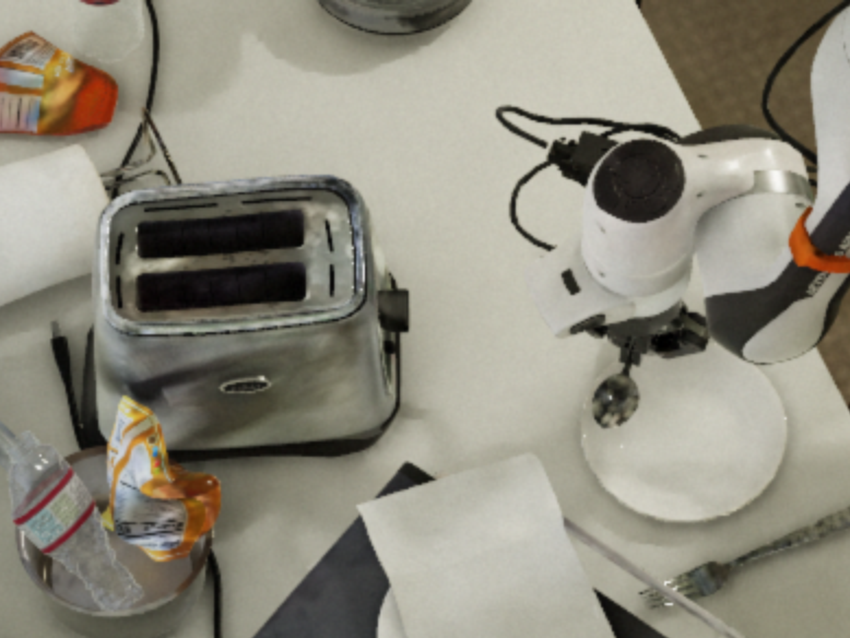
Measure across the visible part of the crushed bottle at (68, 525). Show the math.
True size ≈ 6.0 cm
Edges: (39, 548), (95, 505)
Size in pixels = √((95 - 39)² + (548 - 505)²) = 71 px
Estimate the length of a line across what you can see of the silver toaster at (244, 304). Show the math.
True size ≈ 24.0 cm
Edges: (244, 179), (244, 456)
Size in pixels = 456 - 179 = 277 px
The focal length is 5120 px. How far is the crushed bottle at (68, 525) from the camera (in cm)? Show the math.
Distance from the camera = focal length · true size / size in pixels = 5120 · 6.0 / 71 = 432.7 cm
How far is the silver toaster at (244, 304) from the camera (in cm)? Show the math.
Distance from the camera = focal length · true size / size in pixels = 5120 · 24.0 / 277 = 443.6 cm
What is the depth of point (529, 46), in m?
4.439
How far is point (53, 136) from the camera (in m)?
4.393
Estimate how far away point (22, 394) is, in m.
4.272
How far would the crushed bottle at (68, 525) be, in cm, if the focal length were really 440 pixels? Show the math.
Distance from the camera = focal length · true size / size in pixels = 440 · 6.0 / 71 = 37.2 cm
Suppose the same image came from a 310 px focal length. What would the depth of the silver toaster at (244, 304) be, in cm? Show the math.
Distance from the camera = focal length · true size / size in pixels = 310 · 24.0 / 277 = 26.9 cm
